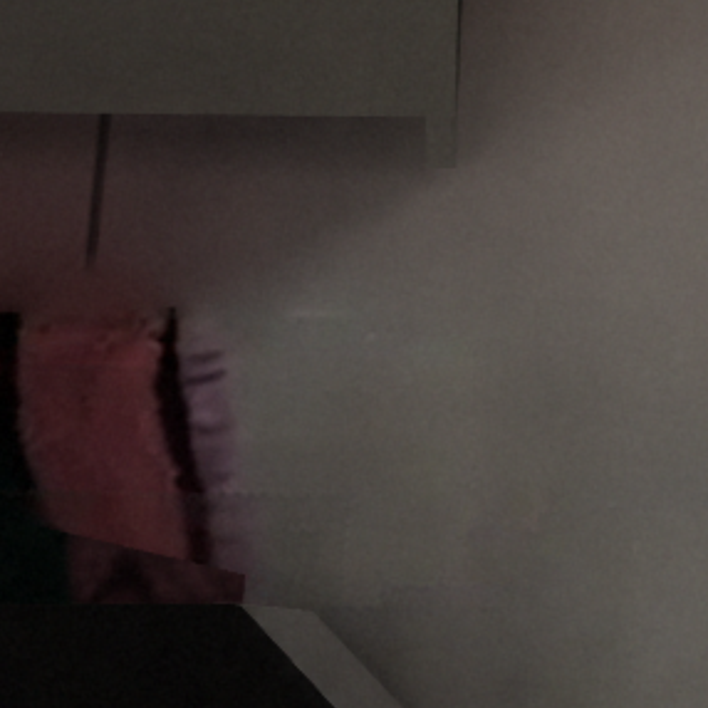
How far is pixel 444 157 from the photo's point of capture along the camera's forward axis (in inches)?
23.56

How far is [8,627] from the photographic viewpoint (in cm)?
35.0

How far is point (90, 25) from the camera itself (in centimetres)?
44.7

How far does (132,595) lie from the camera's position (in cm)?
57.8

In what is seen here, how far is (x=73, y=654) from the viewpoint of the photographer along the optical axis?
34.6 centimetres
